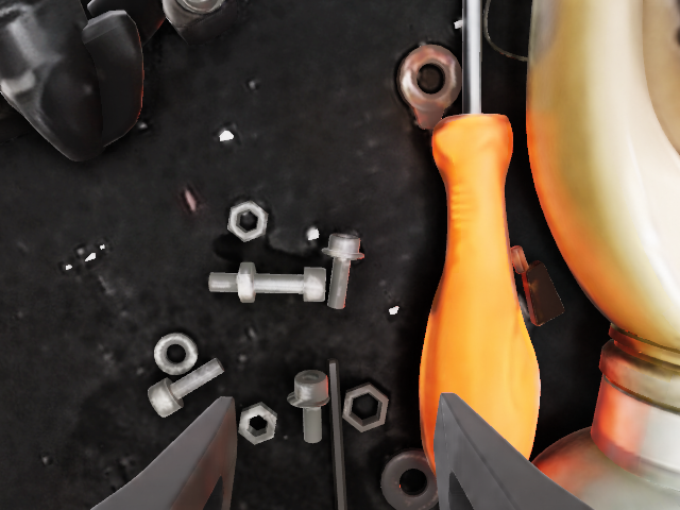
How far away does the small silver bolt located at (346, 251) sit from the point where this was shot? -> 15.8 centimeters.
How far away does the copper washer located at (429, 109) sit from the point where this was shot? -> 16.3 centimeters.
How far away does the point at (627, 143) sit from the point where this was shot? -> 11.7 centimeters.
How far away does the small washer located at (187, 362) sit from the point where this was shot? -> 16.6 centimeters.
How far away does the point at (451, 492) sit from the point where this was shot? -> 10.0 centimeters.
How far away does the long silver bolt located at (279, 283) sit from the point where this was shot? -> 16.0 centimeters.
